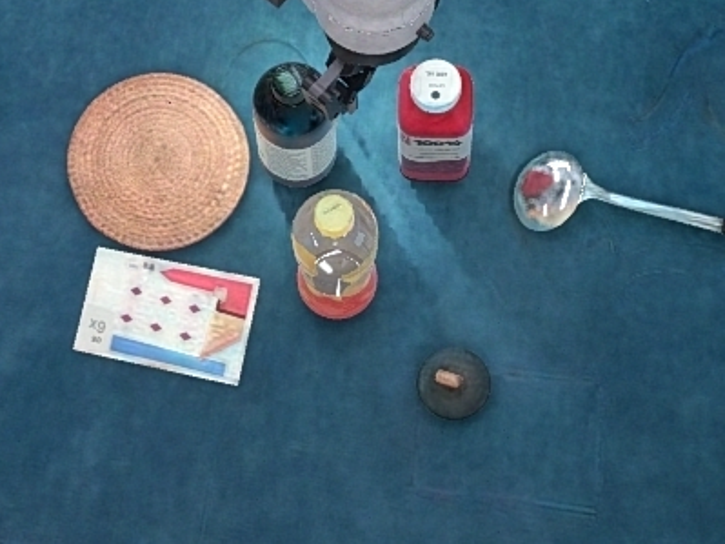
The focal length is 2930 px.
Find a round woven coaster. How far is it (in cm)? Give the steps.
Position in the image: (120, 171)
Edges: (94, 98), (221, 225)
Size in pixels = sqrt((221 - 94)^2 + (225 - 98)^2) = 180 px
Real size: about 15.8 cm
Distance from the camera = focal length * real size / size in pixels = 2930 * 15.8 / 180 = 257.2 cm
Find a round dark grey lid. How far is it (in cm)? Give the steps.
Position in the image: (447, 392)
Edges: (416, 383), (490, 383)
Size in pixels = 490 - 416 = 74 px
Real size: about 6.1 cm
Distance from the camera = focal length * real size / size in pixels = 2930 * 6.1 / 74 = 241.5 cm
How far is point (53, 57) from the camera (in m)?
2.541
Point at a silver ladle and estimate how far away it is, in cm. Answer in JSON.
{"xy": [547, 195], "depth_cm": 242.6}
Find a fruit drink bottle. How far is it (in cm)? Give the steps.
Position in the image: (324, 264)
Edges: (294, 253), (375, 253)
Size in pixels = 375 - 294 = 81 px
Real size: about 6.3 cm
Distance from the camera = focal length * real size / size in pixels = 2930 * 6.3 / 81 = 227.9 cm
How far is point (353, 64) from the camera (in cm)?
214.7
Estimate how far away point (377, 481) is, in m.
2.405
